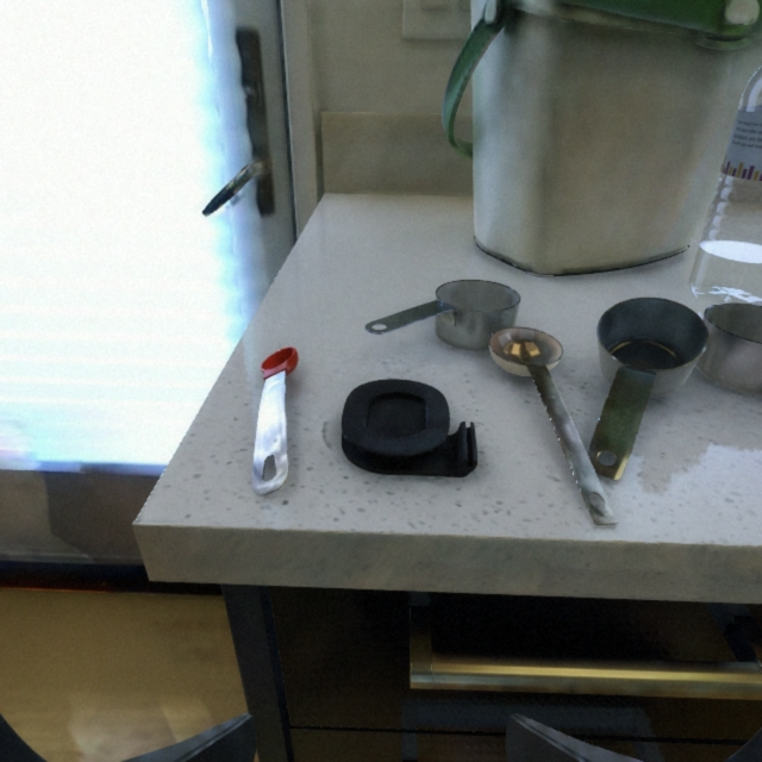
Operator: Up or down, and how much, to bring the fingers in line with the small steel measuring cup at <492, 305> in the wrist camera picture?
Robot: up: 63 mm
Operator: Compute the lateral displacement of the point at <337, 605> from the center of the fingertips.
Robot: left: 21 mm
Operator: How far up or down in the gripper frame must the TCP shift to be aligned with the measuring spoon at <275, 429>?
Robot: up: 29 mm
Operator: How much should the claw move across and up or down to aim at the metal measuring spoon at <544, 353>?
Robot: right: 102 mm / up: 44 mm
Operator: What's the forward offset of the point at <498, 233> from the fingertips along the tool axis?
Robot: 407 mm
